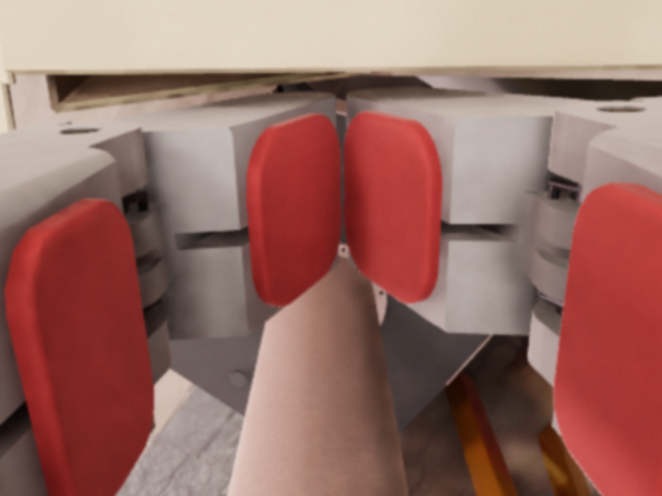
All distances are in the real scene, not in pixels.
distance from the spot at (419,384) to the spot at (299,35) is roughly 983 mm
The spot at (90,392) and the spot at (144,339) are 13 mm apart.
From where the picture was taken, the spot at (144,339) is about 74 mm away.
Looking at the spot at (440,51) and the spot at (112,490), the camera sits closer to the spot at (112,490).
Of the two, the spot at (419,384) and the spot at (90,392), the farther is the spot at (419,384).
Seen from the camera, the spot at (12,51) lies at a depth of 106 mm.
